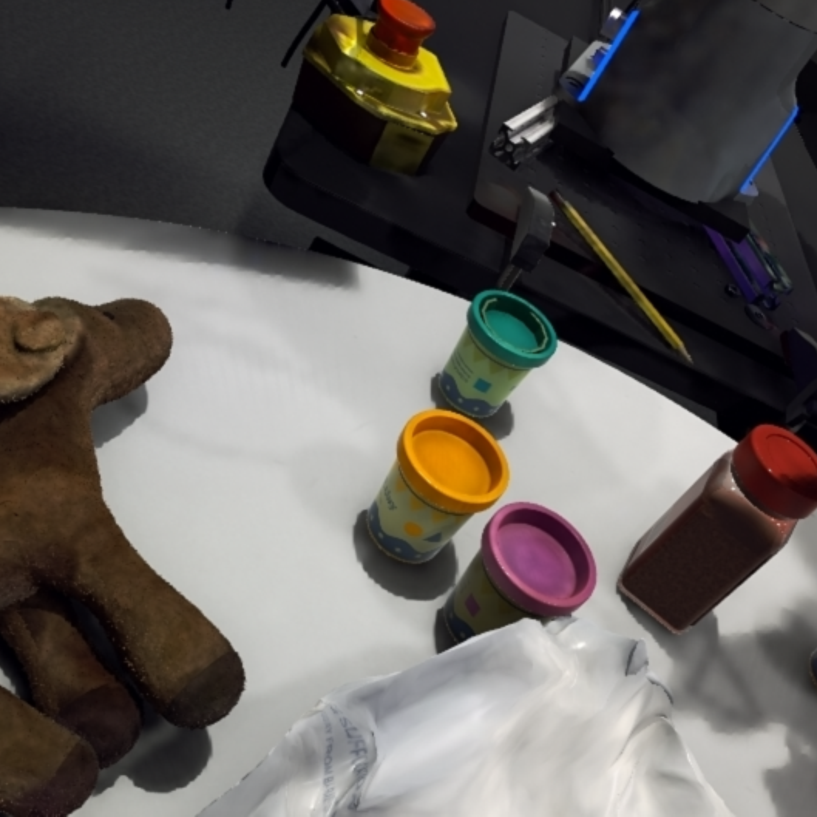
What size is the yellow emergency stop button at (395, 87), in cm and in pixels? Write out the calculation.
Physical size ≈ 11.9 cm
Edge pixels: (316, 26), (452, 131)
Size in pixels = √((452 − 316)² + (131 − 26)²) = 172 px
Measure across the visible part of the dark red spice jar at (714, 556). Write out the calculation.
Physical size ≈ 5.3 cm
Edge pixels: (667, 509), (741, 583)
Size in pixels = √((741 − 667)² + (583 − 509)²) = 105 px
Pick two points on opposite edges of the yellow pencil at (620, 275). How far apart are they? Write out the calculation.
Physical size ≈ 15.2 cm
Edge pixels: (551, 190), (692, 364)
Size in pixels = √((692 − 551)² + (364 − 190)²) = 224 px
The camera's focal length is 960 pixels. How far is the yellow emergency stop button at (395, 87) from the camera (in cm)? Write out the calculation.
Depth = focal length × physical size ÷ size in pixels = 960 × 11.9 ÷ 172 = 66.4 cm
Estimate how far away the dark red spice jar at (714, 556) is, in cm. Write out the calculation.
Depth = focal length × physical size ÷ size in pixels = 960 × 5.3 ÷ 105 = 48.5 cm
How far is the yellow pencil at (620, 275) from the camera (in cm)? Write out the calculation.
Depth = focal length × physical size ÷ size in pixels = 960 × 15.2 ÷ 224 = 65.1 cm
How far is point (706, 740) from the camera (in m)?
0.44
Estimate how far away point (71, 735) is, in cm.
27.3
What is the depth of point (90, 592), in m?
0.31
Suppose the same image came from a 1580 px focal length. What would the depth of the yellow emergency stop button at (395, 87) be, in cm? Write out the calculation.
Depth = focal length × physical size ÷ size in pixels = 1580 × 11.9 ÷ 172 = 109.3 cm
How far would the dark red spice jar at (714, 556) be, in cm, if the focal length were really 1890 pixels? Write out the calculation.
Depth = focal length × physical size ÷ size in pixels = 1890 × 5.3 ÷ 105 = 95.4 cm
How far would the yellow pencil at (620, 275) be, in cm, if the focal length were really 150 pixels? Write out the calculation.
Depth = focal length × physical size ÷ size in pixels = 150 × 15.2 ÷ 224 = 10.2 cm
